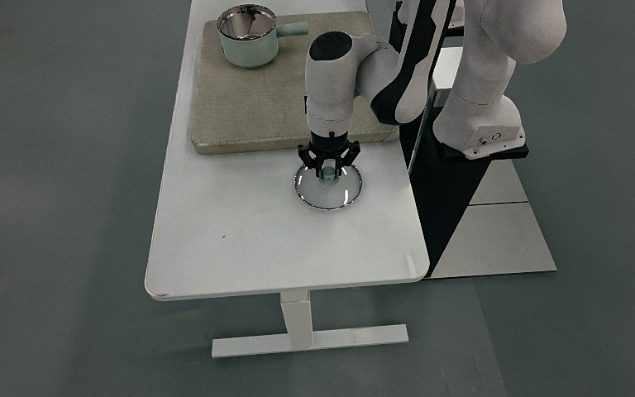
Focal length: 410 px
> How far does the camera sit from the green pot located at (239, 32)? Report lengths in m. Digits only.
1.21
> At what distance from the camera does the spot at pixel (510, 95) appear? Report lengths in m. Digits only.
2.27
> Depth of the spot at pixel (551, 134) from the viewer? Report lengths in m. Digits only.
2.11
